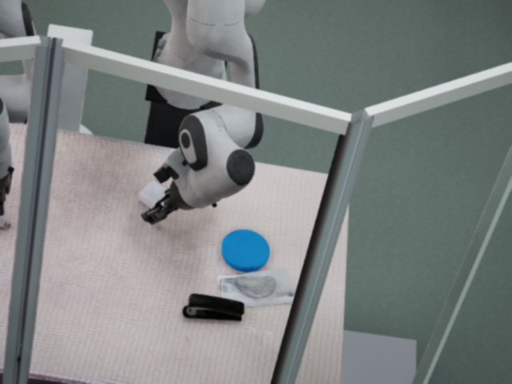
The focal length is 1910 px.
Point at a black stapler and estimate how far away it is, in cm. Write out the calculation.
Pixel: (220, 306)
Opposite edges: (187, 305), (244, 309)
Span in the image = sqrt((244 - 187)**2 + (309 - 305)**2) = 57 px
Actual span ~ 12.0 cm
Depth = focal length * actual span / span in the image = 1910 * 12.0 / 57 = 402.1 cm
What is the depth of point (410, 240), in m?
5.083
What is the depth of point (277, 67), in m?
5.384
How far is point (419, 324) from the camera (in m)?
4.920
